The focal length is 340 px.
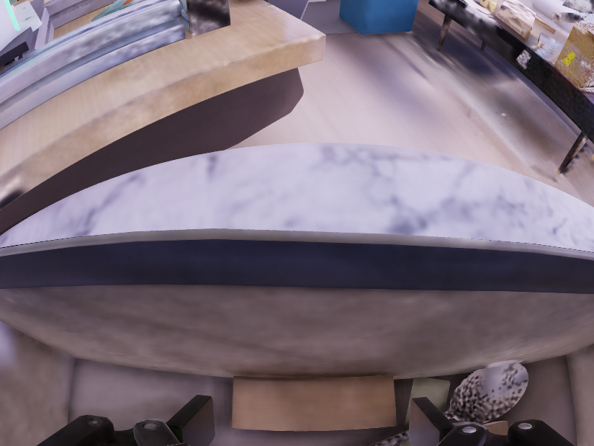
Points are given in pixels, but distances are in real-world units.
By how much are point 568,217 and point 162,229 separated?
314 mm

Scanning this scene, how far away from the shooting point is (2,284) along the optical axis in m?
0.076

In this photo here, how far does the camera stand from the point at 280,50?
248 mm

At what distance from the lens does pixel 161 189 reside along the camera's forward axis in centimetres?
22.8

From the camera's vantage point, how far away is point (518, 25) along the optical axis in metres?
1.188

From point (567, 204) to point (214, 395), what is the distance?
302 mm

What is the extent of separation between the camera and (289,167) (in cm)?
23.8

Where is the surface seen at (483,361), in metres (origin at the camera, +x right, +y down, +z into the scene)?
(0.088, 0.066, 0.134)

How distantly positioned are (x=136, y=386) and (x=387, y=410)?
0.128 m

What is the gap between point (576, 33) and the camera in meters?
0.884

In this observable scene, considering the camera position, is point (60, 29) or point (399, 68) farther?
point (399, 68)

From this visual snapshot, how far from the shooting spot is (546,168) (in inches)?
50.38

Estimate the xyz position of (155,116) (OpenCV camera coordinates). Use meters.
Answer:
(-0.108, -0.080, 0.231)

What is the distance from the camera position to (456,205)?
0.725 ft

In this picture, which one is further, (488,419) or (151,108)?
(151,108)

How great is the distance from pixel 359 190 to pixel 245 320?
150mm

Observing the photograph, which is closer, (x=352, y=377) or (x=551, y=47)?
(x=352, y=377)
